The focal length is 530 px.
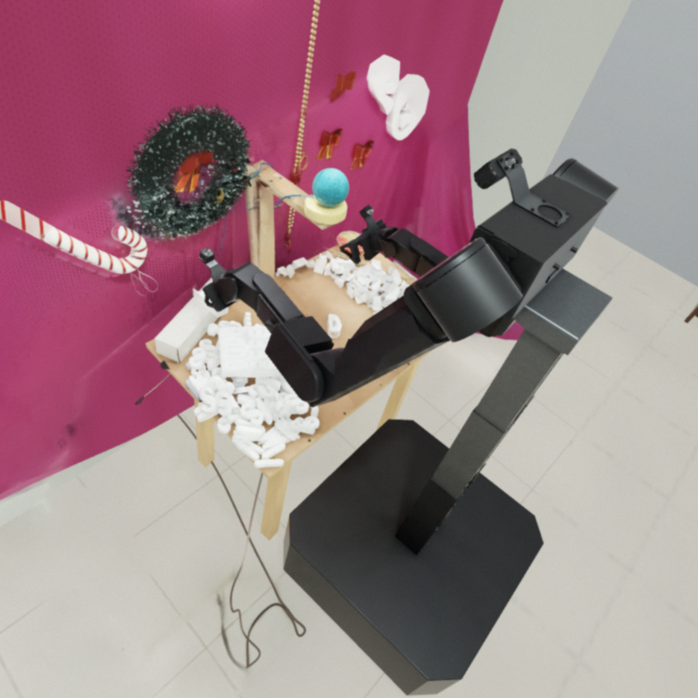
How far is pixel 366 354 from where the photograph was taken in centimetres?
89.6

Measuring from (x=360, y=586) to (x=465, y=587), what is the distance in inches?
11.69

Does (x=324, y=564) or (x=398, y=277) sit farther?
(x=398, y=277)

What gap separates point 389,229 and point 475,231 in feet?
2.151

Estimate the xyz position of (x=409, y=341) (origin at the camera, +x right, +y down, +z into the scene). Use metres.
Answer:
(0.093, -0.012, 0.825)

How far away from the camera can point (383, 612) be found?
141.7 cm

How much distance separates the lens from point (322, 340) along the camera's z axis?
1047 millimetres

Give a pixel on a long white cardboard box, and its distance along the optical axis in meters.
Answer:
(183, 333), 1.328 meters

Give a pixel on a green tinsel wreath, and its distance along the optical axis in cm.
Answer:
[150, 192], 117.2 cm

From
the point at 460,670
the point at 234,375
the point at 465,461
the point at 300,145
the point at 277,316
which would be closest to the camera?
the point at 277,316

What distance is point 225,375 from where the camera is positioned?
1.265 m

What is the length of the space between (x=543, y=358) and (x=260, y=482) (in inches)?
31.95

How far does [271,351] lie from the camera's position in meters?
1.061

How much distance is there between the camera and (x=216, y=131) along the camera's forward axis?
1.192 m

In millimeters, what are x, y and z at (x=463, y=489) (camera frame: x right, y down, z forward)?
(263, 324, 1242)

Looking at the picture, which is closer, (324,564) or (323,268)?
(324,564)

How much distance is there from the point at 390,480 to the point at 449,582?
1.095 ft

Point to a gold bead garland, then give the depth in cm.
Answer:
(294, 176), 157.2 cm

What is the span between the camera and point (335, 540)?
59.89 inches

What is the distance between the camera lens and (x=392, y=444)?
176.7 cm
